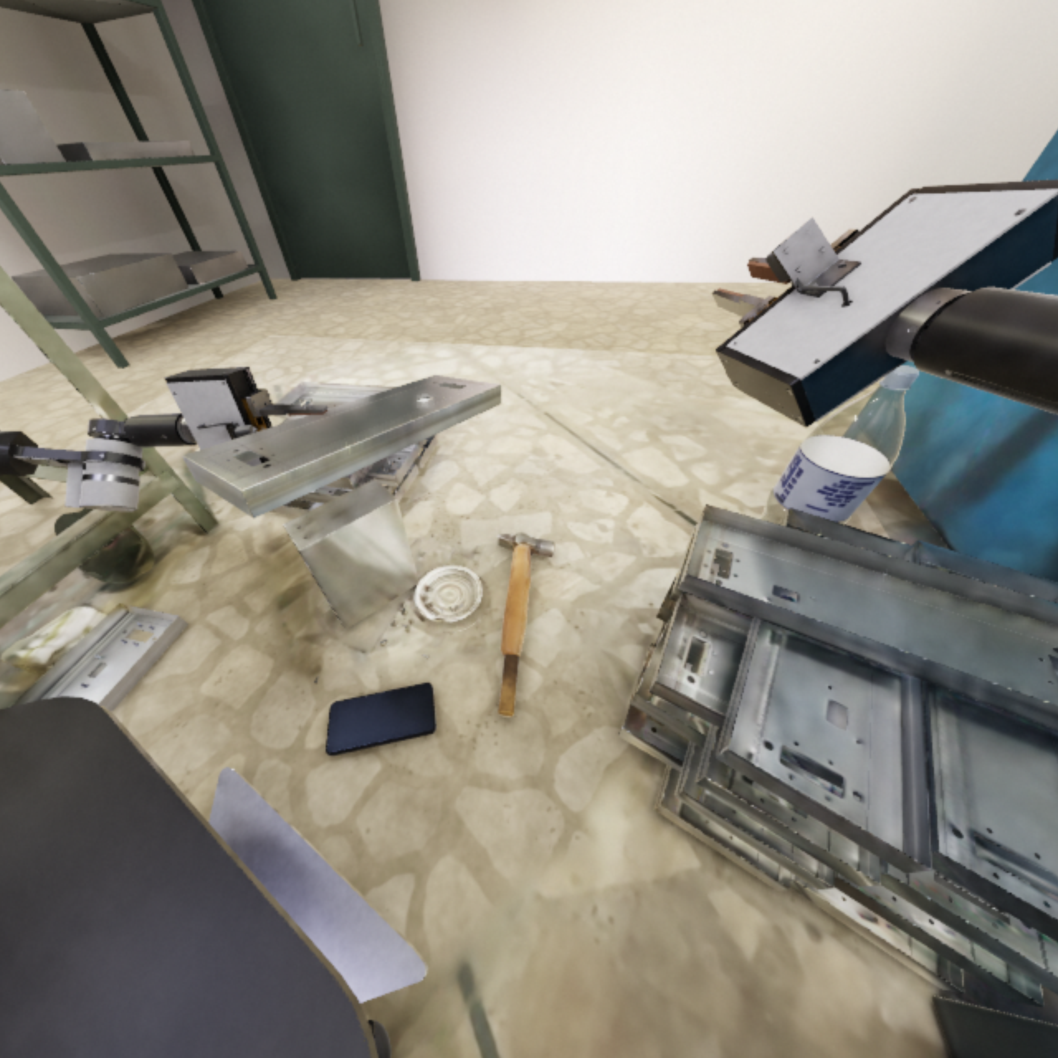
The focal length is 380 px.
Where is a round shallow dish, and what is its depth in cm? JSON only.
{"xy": [448, 590], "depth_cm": 71.5}
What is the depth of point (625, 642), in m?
0.627
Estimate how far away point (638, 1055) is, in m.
0.345
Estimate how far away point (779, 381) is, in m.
0.251
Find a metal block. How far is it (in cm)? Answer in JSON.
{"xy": [366, 561], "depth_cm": 61.3}
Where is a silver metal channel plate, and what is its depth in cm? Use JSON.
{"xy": [382, 424], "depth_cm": 44.2}
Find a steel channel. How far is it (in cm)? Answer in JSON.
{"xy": [971, 617], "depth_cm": 40.9}
